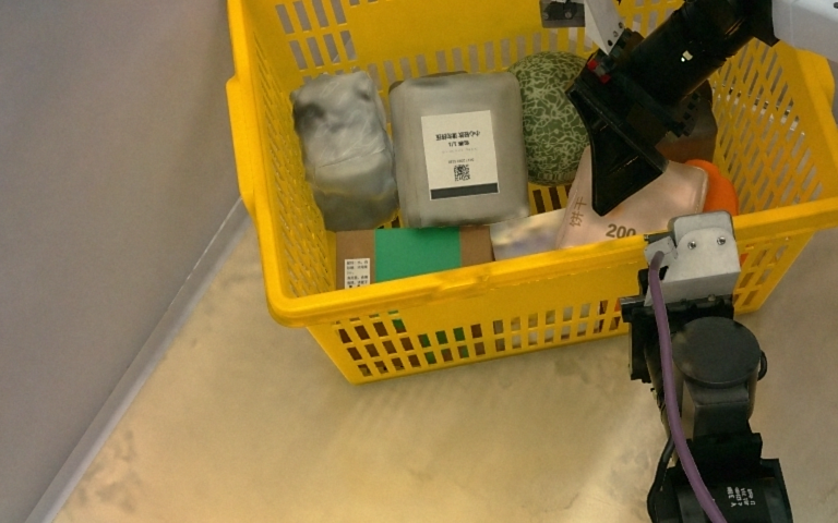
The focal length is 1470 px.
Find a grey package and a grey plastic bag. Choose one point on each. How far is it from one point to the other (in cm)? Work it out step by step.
Grey package: pixel (478, 174), depth: about 122.9 cm
Grey plastic bag: pixel (322, 106), depth: about 126.7 cm
Difference in the image plane: about 14.7 cm
Depth difference = 126.7 - 122.9 = 3.8 cm
Straight-line distance = sqrt(difference in the image plane^2 + depth difference^2) = sqrt(14.7^2 + 3.8^2) = 15.2 cm
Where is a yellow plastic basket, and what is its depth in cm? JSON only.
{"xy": [435, 300], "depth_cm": 108.1}
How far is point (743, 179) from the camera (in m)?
1.364
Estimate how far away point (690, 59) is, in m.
1.128
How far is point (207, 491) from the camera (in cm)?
127.0
